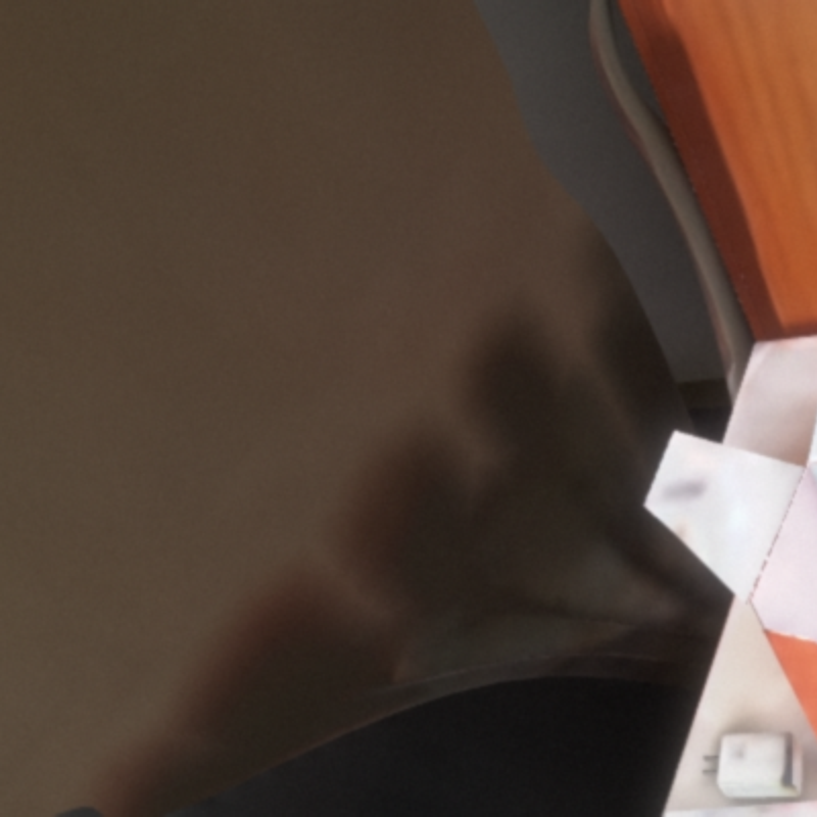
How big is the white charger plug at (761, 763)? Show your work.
True span ≈ 6.2 cm
Endpoints: (719, 763), (800, 763)
Span in pixels = 800 − 719 = 81 px
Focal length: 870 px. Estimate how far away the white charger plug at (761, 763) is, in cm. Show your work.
Distance = focal length × true span / span in pixels = 870 × 6.2 / 81 = 66.6 cm
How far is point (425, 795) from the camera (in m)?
1.795
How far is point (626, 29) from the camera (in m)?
1.771
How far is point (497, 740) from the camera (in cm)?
181.9
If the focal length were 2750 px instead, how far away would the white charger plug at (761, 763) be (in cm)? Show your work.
Distance = focal length × true span / span in pixels = 2750 × 6.2 / 81 = 210.5 cm
